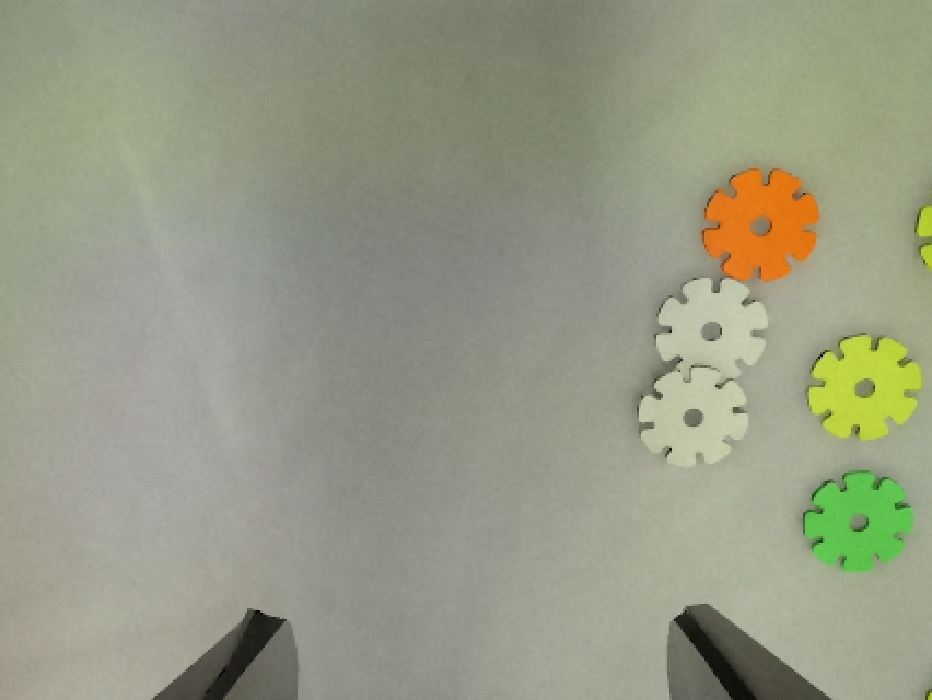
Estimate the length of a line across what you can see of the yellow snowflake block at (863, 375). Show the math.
True span ≈ 3.1 cm
Edges: (858, 437), (868, 334)
Span in pixels = sqrt((868 - 858)^2 + (437 - 334)^2) = 103 px
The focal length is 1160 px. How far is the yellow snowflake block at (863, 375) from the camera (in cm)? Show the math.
Distance = focal length * true span / span in pixels = 1160 * 3.1 / 103 = 34.9 cm
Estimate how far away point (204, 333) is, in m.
0.341
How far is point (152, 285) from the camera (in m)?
0.338
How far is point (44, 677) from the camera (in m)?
0.376
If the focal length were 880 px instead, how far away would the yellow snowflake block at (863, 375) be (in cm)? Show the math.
Distance = focal length * true span / span in pixels = 880 * 3.1 / 103 = 26.5 cm
